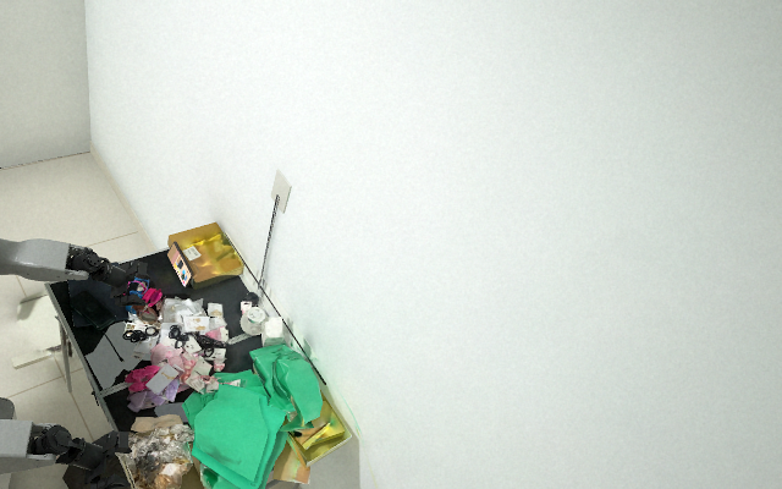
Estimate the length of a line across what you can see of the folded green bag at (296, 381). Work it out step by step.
Actual size ~ 23.4 cm
Opposite edges: (294, 357), (302, 428)
Size in the image = sqrt((302 - 294)**2 + (428 - 357)**2) = 71 px
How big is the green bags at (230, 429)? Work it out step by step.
Actual size ~ 21.6 cm
Opposite edges: (195, 418), (266, 441)
Size in the image = sqrt((266 - 195)**2 + (441 - 418)**2) = 75 px
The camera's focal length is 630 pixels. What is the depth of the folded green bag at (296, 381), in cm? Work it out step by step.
Distance = focal length * actual size / size in the image = 630 * 23.4 / 71 = 207.6 cm
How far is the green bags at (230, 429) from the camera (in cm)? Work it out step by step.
Distance = focal length * actual size / size in the image = 630 * 21.6 / 75 = 181.4 cm
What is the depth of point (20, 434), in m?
1.396
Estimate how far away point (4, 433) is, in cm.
138.3
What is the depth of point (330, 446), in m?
1.974
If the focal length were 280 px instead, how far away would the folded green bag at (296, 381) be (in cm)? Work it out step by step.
Distance = focal length * actual size / size in the image = 280 * 23.4 / 71 = 92.3 cm
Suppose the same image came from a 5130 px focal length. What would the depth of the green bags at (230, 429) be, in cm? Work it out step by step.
Distance = focal length * actual size / size in the image = 5130 * 21.6 / 75 = 1477.4 cm
